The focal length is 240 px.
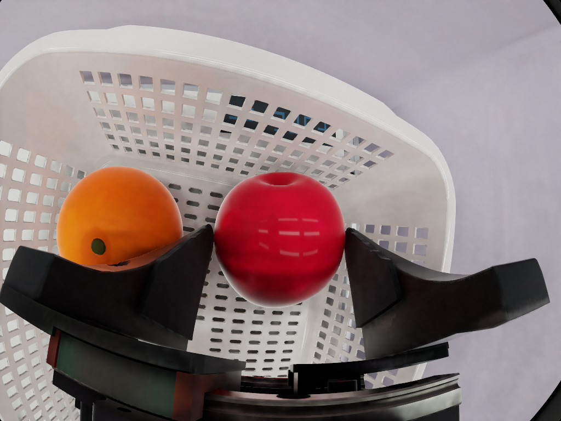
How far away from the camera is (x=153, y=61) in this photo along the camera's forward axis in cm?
7.1

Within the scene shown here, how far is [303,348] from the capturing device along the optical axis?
19.4 cm

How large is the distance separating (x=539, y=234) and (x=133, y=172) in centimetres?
26.5

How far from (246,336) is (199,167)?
138 mm

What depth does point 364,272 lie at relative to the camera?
0.361 feet

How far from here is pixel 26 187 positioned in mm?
76

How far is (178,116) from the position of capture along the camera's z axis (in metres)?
0.11

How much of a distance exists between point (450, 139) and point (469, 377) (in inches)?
8.75

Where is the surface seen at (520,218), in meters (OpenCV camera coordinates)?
(0.180, 0.006, 0.117)

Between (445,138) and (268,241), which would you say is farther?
(445,138)

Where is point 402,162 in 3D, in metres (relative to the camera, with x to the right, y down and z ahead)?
(0.072, -0.028, 0.127)

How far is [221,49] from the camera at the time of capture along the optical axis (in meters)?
0.08

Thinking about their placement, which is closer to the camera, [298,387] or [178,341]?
[298,387]

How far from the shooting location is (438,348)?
0.07 metres

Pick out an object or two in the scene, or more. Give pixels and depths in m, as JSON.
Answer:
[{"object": "red apple", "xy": [282, 246], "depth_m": 0.105}, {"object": "white plastic basket", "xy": [39, 102], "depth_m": 0.068}]

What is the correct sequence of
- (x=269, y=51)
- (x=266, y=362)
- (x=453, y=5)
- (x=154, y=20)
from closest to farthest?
(x=453, y=5)
(x=154, y=20)
(x=269, y=51)
(x=266, y=362)

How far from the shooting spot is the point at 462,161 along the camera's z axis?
169mm

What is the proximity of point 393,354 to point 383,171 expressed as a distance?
0.348 feet
